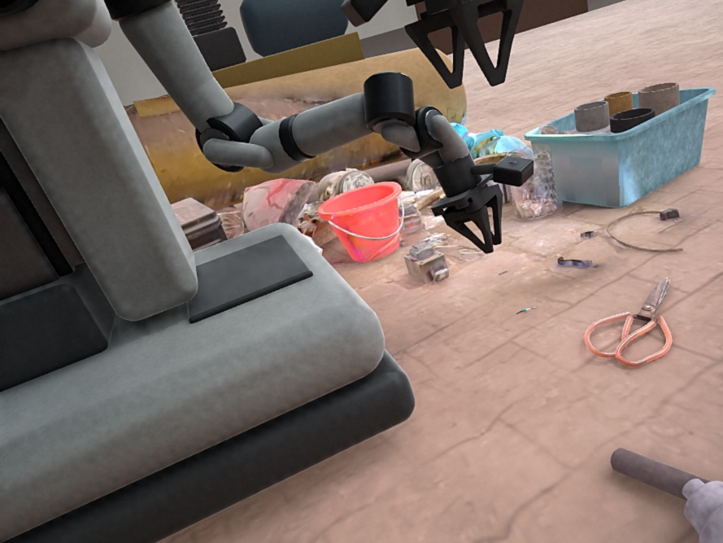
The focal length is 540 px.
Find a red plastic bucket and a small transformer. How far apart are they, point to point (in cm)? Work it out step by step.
Red plastic bucket: pixel (367, 232), depth ≈ 112.1 cm
Small transformer: pixel (430, 263), depth ≈ 98.7 cm
Gap across the image ≈ 15.0 cm
Depth gap = 112.1 - 98.7 = 13.4 cm
Distance = √(gap across the image² + depth gap²) = √(15.0² + 13.4²) = 20.1 cm
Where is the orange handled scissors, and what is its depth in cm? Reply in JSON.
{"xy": [655, 304], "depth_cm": 73.6}
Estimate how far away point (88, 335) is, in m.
0.588
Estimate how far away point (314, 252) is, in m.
0.747
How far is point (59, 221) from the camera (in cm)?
55.8
